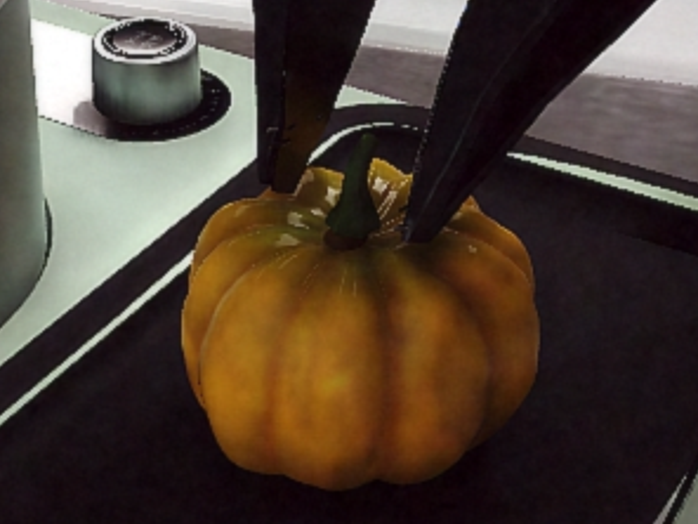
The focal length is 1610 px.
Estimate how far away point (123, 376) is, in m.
0.41
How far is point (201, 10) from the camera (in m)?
0.67
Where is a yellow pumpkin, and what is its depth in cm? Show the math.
Pixel: (319, 286)
Opposite edges: (202, 406), (523, 243)
Size in the image = sqrt((523 - 202)^2 + (406 - 243)^2) = 360 px
Physical size ≈ 8.1 cm
Distance from the camera = focal length * physical size / size in the image = 1610 * 8.1 / 360 = 36.2 cm
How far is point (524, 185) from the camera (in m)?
0.47
